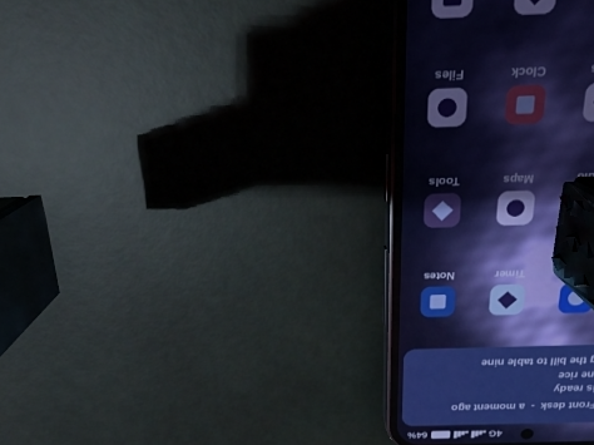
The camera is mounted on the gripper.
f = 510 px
the spot at pixel [422, 260] camera distance = 12cm
the spot at pixel [114, 425] camera depth = 15cm
the spot at pixel [558, 380] ↔ the spot at pixel [422, 260] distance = 5cm
distance from camera to the spot at pixel [558, 380] = 14cm
less depth (the spot at pixel [430, 78] vs the spot at pixel [1, 245]) = The spot at pixel [1, 245]
the spot at pixel [337, 39] depth estimate = 11cm
depth reading for the spot at pixel [509, 310] = 13cm
